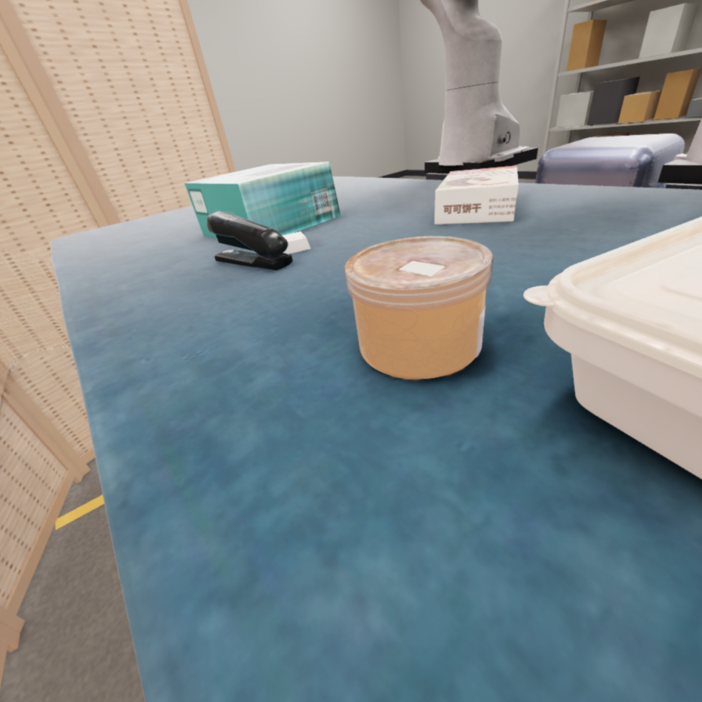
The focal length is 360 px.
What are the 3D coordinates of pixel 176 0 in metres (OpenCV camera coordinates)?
(-0.520, -1.046, 1.109)

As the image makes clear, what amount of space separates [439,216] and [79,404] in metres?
1.230

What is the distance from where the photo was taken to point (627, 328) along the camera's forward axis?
122 mm

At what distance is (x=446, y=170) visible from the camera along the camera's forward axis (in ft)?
2.765

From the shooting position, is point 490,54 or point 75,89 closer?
point 490,54

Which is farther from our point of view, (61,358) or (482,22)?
(61,358)

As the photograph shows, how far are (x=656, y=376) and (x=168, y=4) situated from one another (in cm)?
156.2

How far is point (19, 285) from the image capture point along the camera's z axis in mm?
974

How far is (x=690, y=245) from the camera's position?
0.583 feet

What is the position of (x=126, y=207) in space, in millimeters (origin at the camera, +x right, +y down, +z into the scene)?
(-703, -447, 1148)

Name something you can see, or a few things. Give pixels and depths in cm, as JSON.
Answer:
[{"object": "cookie box", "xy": [494, 204], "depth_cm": 45.2}, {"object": "black stapler", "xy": [225, 230], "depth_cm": 43.1}, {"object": "beige lidded food container", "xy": [637, 398], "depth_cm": 14.0}, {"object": "jar", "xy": [402, 339], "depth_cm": 19.7}]

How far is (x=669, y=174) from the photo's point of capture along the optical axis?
20.30 inches

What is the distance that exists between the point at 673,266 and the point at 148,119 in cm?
141.2

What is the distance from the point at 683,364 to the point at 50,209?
134.1cm

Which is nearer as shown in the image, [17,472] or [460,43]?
[460,43]

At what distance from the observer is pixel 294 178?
20.84 inches

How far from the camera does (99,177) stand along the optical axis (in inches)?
42.49

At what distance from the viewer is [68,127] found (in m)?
0.996
